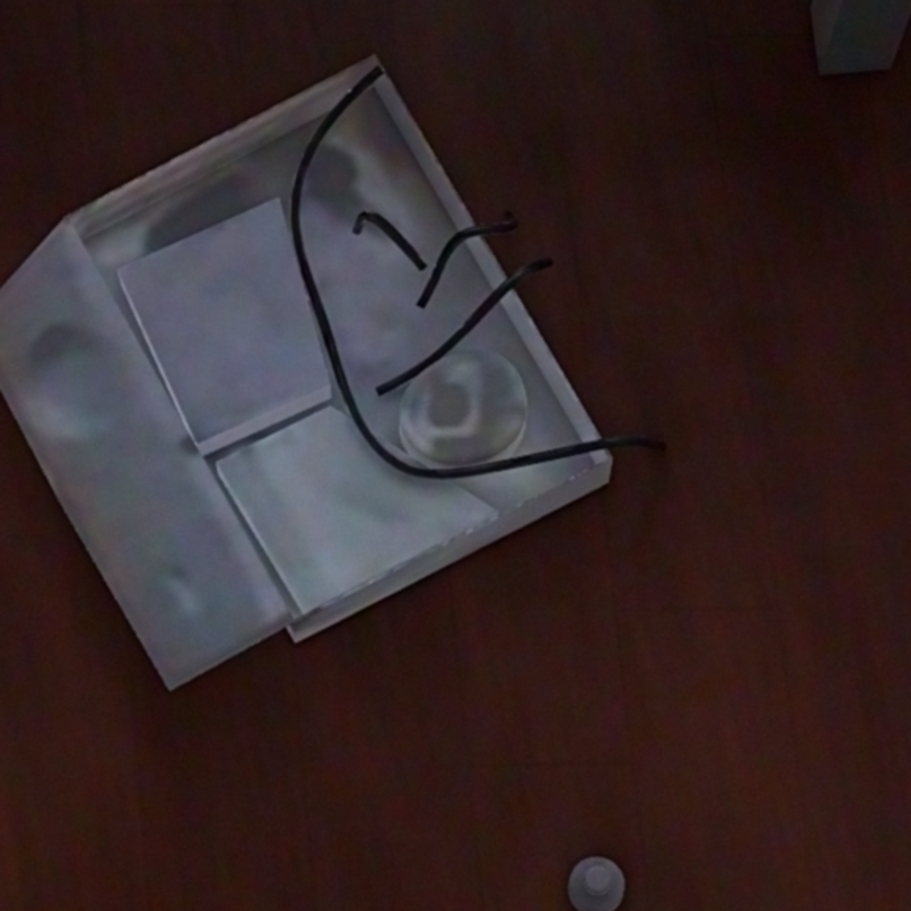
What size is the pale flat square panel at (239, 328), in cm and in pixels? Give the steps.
Physical size ≈ 15.0 cm
Edge pixels: (197, 233), (275, 408)
Apparent size = √((275 − 197)² + (408 − 233)²) = 192 px
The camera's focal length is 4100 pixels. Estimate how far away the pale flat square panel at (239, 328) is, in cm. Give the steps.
Depth = focal length × physical size ÷ apparent size = 4100 × 15.0 ÷ 192 = 320.3 cm
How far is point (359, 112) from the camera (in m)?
3.178
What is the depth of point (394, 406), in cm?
310.7
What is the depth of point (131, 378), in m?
3.047
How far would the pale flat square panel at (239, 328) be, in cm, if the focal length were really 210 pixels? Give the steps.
Depth = focal length × physical size ÷ apparent size = 210 × 15.0 ÷ 192 = 16.4 cm
